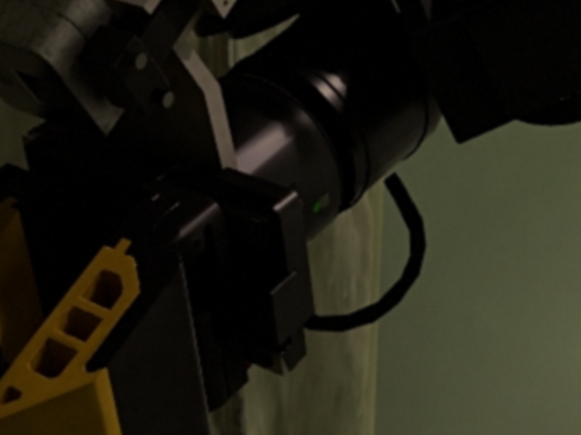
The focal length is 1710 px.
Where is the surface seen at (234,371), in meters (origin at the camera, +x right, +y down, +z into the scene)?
(-0.016, 0.044, 0.491)

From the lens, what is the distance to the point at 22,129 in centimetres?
81.1

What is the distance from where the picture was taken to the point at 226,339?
1.564 ft

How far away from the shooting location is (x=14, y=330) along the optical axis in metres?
0.485

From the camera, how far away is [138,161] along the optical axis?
1.573 ft

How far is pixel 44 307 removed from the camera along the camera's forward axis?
0.493 m

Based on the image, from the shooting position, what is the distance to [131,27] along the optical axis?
0.435 m

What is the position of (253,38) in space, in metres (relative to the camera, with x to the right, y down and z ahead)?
(-0.024, -0.114, 1.086)

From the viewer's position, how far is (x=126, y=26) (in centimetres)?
43.6

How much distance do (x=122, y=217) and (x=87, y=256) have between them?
30 millimetres

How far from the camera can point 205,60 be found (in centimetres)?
101.7

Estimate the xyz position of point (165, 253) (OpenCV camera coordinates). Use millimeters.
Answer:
(-33, 9, 446)

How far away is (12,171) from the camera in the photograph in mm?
490
